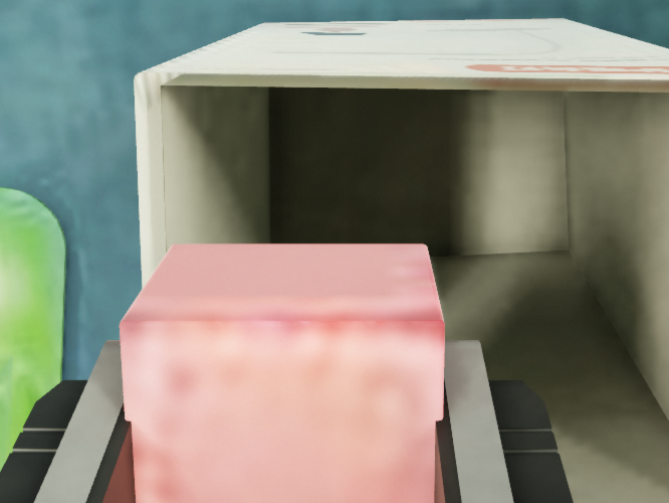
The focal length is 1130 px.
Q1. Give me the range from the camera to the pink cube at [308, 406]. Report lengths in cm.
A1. 12.1 centimeters.

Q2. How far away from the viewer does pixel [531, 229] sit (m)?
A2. 0.381 meters.

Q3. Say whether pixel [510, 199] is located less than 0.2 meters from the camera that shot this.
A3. No.

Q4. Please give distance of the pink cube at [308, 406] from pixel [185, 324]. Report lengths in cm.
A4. 1.6 centimeters.

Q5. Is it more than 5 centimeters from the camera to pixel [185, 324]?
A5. Yes.

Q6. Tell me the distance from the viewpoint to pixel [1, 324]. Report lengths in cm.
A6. 39.9 centimeters.

